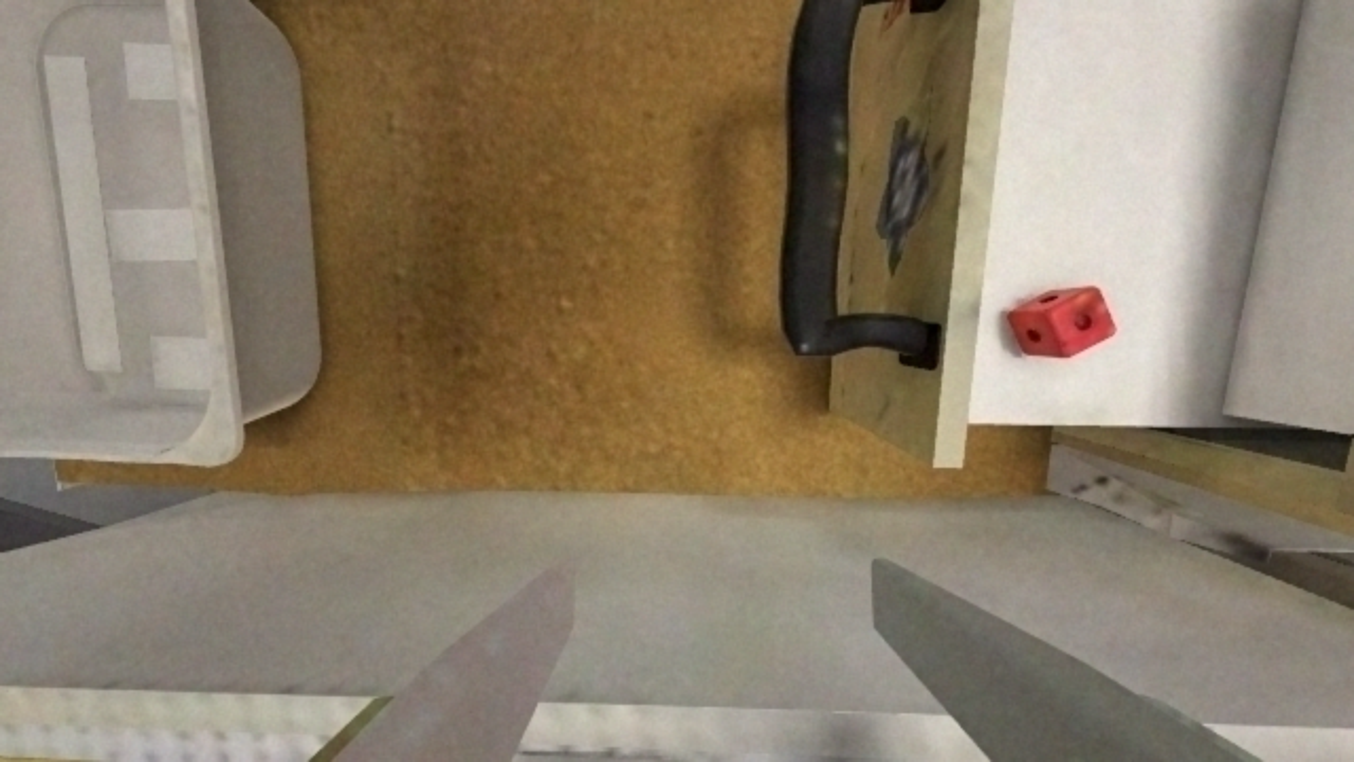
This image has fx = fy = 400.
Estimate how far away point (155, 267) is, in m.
0.377
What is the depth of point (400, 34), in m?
0.353
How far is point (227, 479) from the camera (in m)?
0.403
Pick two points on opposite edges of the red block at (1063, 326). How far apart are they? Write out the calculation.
Physical size ≈ 4.5 cm
Edge pixels: (1046, 292), (1077, 353)
Size in pixels = sqrt((1077 - 1046)^2 + (353 - 292)^2) = 68 px
